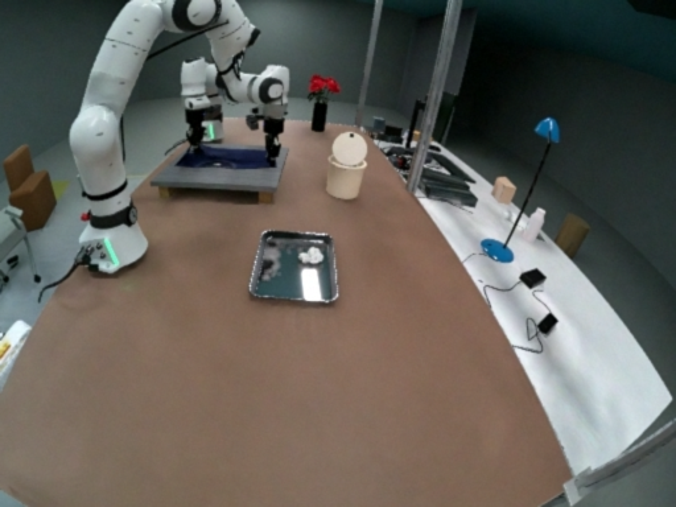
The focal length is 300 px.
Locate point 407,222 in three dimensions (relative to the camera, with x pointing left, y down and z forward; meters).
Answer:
(-0.244, -0.109, 1.022)

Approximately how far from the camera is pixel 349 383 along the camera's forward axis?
51.0 centimetres

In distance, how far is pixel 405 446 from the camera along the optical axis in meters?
0.418

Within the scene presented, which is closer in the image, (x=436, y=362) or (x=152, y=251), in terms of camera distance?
(x=436, y=362)

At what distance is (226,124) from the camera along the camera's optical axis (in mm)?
1800

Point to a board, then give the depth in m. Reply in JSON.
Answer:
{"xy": [231, 181], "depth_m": 0.924}

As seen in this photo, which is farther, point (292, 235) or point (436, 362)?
point (292, 235)

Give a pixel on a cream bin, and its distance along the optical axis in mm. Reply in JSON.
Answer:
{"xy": [342, 186], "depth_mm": 1051}

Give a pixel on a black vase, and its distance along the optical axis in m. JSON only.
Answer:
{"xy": [318, 108], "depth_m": 1.740}

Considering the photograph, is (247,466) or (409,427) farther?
(409,427)

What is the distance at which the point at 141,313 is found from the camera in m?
0.545

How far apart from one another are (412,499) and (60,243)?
109.23 inches

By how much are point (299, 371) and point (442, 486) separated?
1.089 ft

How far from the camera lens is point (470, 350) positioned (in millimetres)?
602

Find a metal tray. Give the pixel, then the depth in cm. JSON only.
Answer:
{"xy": [277, 276], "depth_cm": 70.9}

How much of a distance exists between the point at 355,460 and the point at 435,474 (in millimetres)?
137

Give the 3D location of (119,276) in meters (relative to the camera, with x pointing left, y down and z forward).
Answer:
(0.555, 0.059, 0.611)

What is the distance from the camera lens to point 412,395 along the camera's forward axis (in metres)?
0.502

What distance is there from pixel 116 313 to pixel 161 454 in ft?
1.122

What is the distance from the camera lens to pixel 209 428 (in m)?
0.394

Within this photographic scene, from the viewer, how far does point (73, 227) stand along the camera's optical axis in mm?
1855
